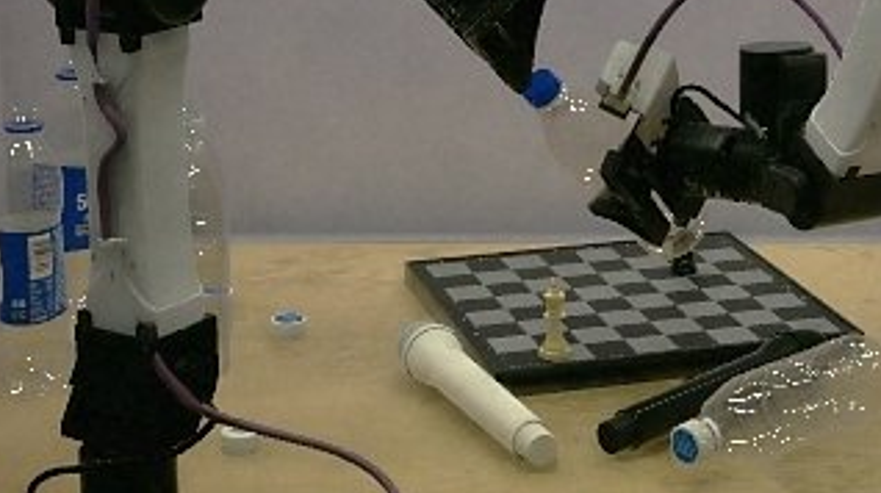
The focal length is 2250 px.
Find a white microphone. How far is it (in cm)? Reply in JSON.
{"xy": [533, 438], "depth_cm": 161.9}
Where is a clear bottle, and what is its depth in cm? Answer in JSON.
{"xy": [34, 300], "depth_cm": 174.5}
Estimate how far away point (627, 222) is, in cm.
179.1
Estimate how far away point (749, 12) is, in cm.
218.4
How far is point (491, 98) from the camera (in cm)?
220.9
